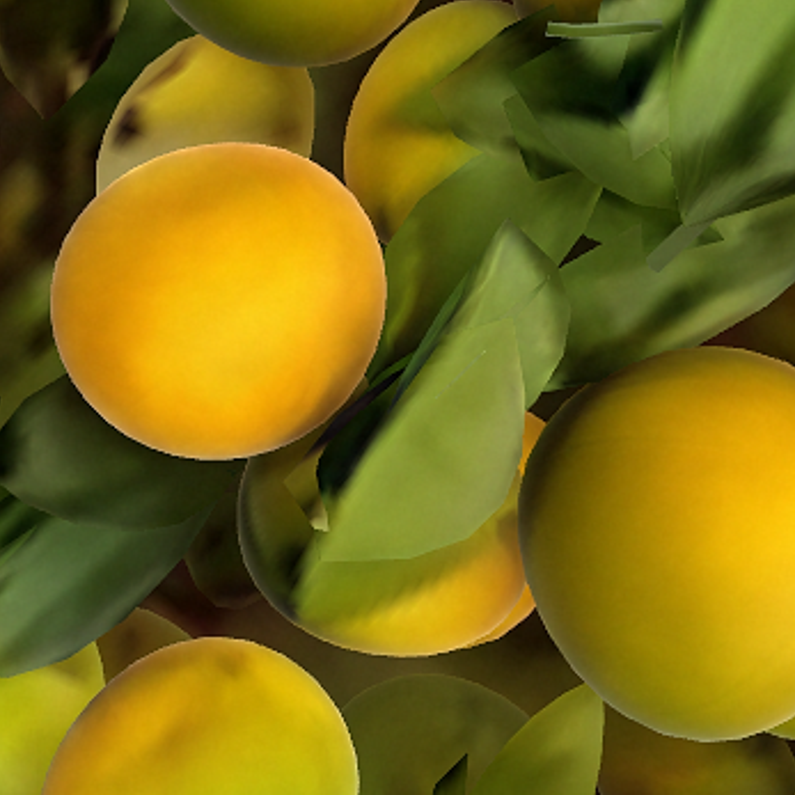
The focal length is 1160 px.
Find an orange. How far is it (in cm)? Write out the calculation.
Location: (225, 241)
Opposite edges: (59, 355), (379, 248)
Apparent size = √((379 - 59)² + (355 - 248)²) = 337 px
Physical size ≈ 5.0 cm
Distance from the camera = focal length × physical size / apparent size = 1160 × 5.0 / 337 = 17.2 cm
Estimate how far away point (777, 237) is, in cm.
17.7
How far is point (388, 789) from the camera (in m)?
0.22
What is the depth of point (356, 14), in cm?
19.7
